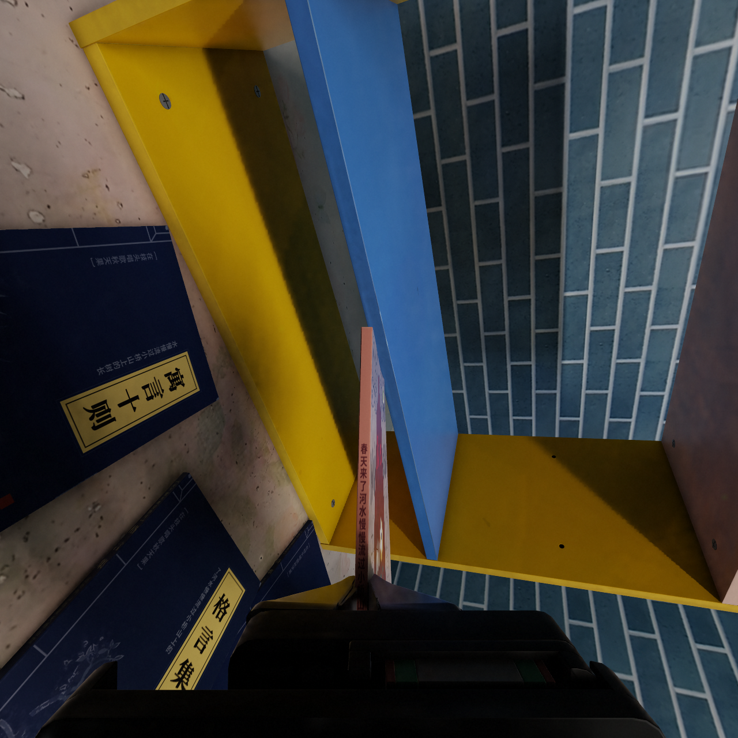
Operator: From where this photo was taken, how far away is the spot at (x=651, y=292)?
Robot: 59.3 centimetres.
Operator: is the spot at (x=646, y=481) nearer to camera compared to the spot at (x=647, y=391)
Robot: Yes.
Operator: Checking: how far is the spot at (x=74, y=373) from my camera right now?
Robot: 22.0 centimetres.
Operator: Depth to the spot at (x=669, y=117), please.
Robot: 48.3 centimetres.
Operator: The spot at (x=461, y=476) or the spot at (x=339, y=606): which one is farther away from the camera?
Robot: The spot at (x=461, y=476).
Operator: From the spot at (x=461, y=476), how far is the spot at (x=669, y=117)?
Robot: 50.1 centimetres.
